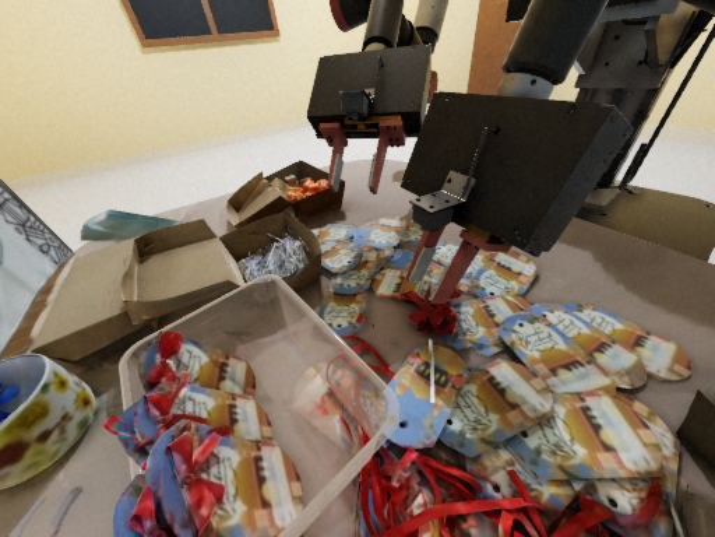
estimated 3D distance, the gift tag @ (229, 378) to the kraft box @ (171, 276): 173 mm.
depth of the surface at (429, 437): 210 mm.
the kraft box @ (171, 276) depth (from camera): 333 mm.
nearer of the surface at (66, 365) and the gift tag @ (229, 378): The gift tag @ (229, 378).
depth at the surface at (183, 399): 194 mm.
line length the surface at (433, 203) to the surface at (183, 399): 238 mm.
depth of the surface at (316, 287): 373 mm.
